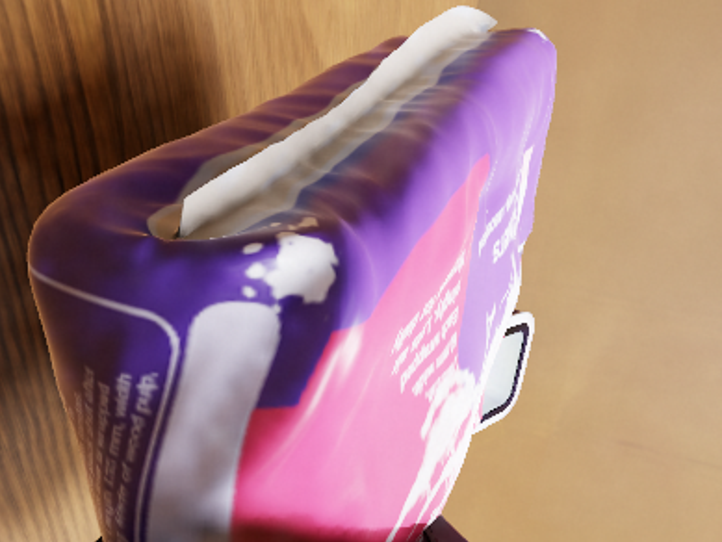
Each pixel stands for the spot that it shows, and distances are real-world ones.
- Based on this photo, what's the distance between the spot at (388, 123) and the spot at (713, 438)? Answer in a sentence.
- A straight line from the spot at (388, 123) to the spot at (713, 438) would be 521 millimetres long.
- In terms of distance to the camera, which is greater: the spot at (13, 116) or the spot at (383, 374)? Answer in a sentence.
- In terms of distance to the camera, between the spot at (13, 116) and the spot at (383, 374) the larger belongs to the spot at (13, 116).
- depth of the spot at (713, 438)
Answer in a sentence.
- The camera is separated from the spot at (713, 438) by 484 millimetres.
- I want to know how far the spot at (388, 123) is from the camera. Answer in a sentence.
- The spot at (388, 123) lies at roughly 84 millimetres from the camera.
- Compute the depth of the spot at (128, 119) in camera coordinates. Tell me briefly.
- The depth at the spot at (128, 119) is 147 millimetres.
